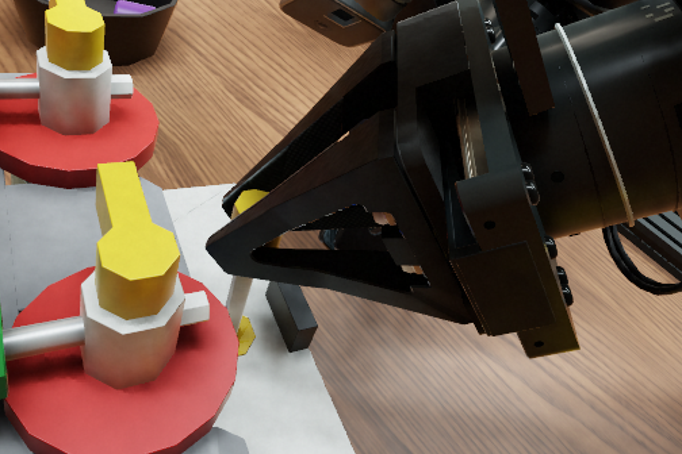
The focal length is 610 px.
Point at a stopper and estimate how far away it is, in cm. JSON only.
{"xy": [125, 326], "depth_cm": 12.3}
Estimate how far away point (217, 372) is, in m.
0.146
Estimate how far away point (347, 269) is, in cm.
18.7
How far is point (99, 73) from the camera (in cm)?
18.2
